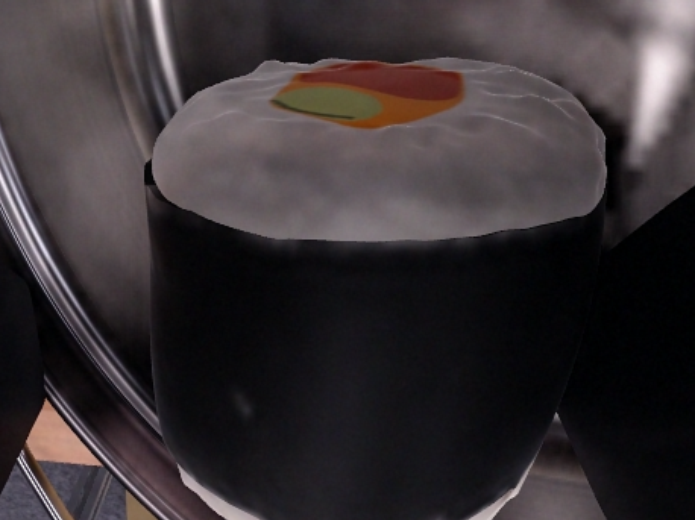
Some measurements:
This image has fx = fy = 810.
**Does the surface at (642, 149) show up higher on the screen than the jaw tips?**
Yes.

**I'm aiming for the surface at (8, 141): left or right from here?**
Left.

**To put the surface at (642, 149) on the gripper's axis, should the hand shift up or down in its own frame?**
Up.

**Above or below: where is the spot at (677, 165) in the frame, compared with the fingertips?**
Above.

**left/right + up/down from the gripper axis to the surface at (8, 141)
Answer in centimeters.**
2.5 cm left, then 1.5 cm up.

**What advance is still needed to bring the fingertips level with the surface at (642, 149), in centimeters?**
0.5 cm.

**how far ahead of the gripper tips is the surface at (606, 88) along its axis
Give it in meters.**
0.007 m.

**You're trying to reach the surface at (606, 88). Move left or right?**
Right.

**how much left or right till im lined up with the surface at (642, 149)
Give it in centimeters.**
2.9 cm right.

